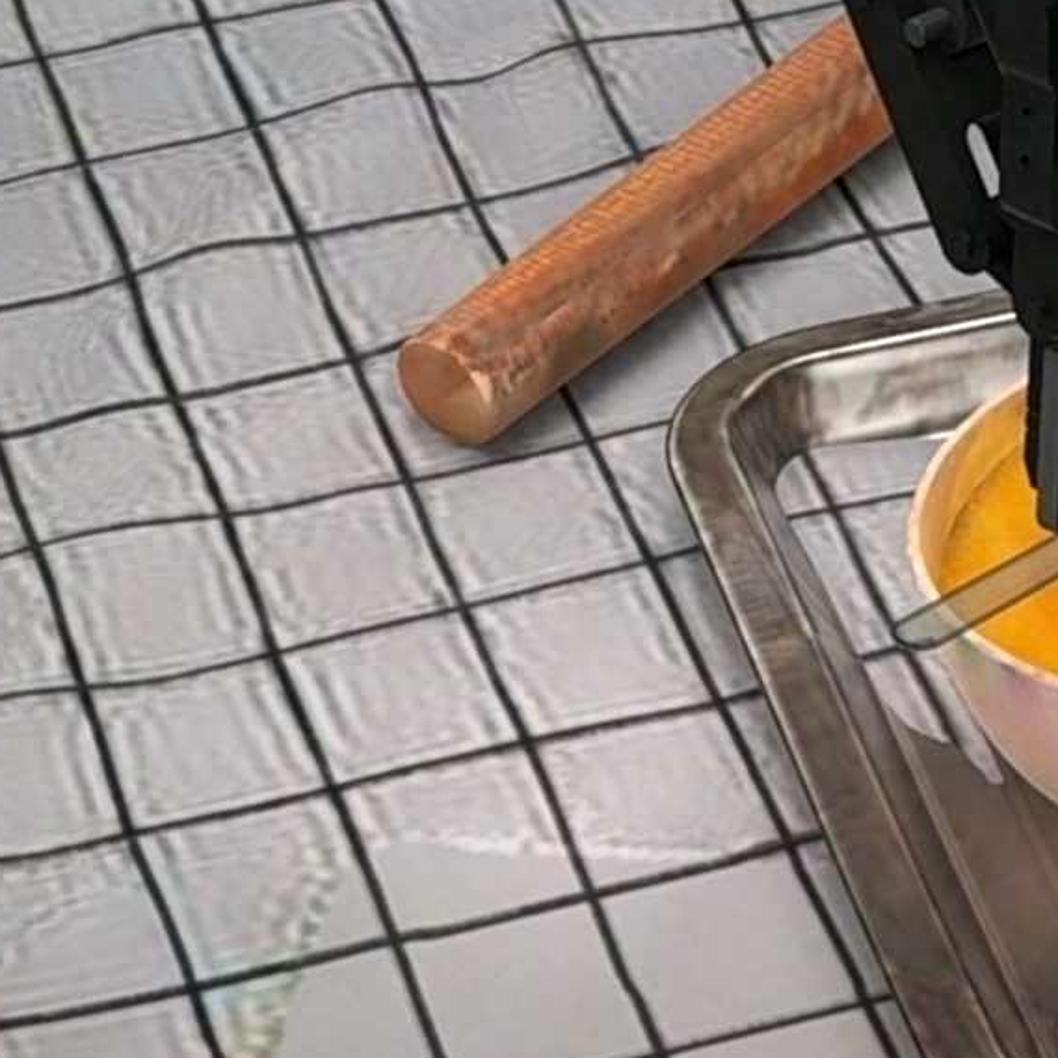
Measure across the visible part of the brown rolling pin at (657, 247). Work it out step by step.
Real size ≈ 2.6 cm
Edge pixels: (611, 186), (688, 288)
Apparent size = √((688 − 611)² + (288 − 186)²) = 128 px
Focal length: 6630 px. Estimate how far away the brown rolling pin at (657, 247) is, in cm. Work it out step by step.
Distance = focal length × real size / apparent size = 6630 × 2.6 / 128 = 134.7 cm
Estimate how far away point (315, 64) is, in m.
1.46
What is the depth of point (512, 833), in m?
1.23
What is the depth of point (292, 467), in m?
1.33
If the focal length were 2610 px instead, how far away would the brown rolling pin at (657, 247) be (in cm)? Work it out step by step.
Distance = focal length × real size / apparent size = 2610 × 2.6 / 128 = 53.0 cm
